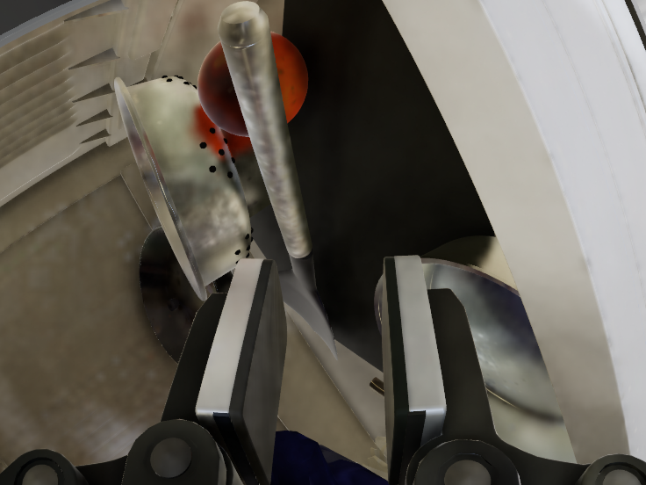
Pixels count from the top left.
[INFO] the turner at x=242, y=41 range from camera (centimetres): 8.3
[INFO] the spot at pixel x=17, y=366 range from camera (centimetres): 24.3
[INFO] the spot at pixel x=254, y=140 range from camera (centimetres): 11.4
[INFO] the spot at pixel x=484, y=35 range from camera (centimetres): 5.4
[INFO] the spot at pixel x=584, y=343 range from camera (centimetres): 6.9
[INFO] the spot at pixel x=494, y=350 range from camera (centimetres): 15.1
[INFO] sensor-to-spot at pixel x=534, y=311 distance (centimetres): 7.6
